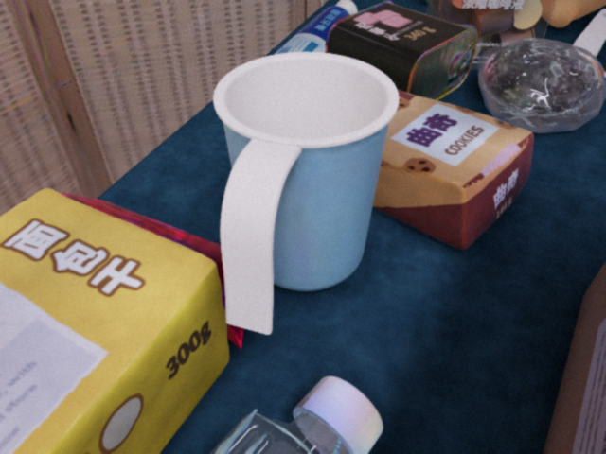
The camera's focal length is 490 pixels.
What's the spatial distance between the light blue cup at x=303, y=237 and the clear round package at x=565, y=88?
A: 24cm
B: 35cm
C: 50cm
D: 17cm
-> A
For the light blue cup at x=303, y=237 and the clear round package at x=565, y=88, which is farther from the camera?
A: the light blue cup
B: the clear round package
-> B
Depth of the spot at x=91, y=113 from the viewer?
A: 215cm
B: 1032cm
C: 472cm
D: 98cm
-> D
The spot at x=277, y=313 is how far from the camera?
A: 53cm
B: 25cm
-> B
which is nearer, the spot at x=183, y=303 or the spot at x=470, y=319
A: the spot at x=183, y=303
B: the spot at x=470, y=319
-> A
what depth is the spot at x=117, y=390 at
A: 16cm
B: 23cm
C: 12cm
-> A
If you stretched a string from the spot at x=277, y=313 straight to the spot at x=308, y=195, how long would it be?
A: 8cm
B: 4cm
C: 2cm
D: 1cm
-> A
